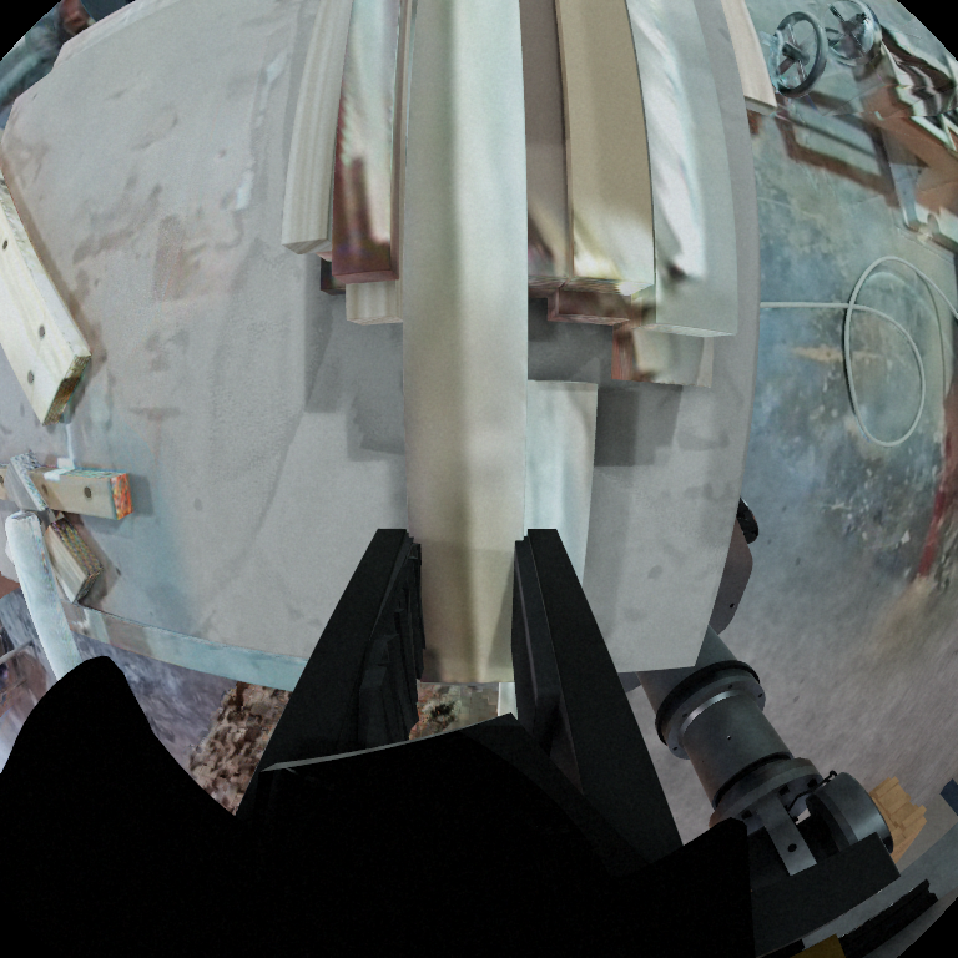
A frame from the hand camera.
What's the lateral misalignment of the slat at column 364, row 250 relative to the jaws, in millimeters? -> That's 34 mm to the left.
How far ahead, along the approach direction, is the slat at column 364, row 250 from the gripper fingers, in millimeters? -> Approx. 59 mm.
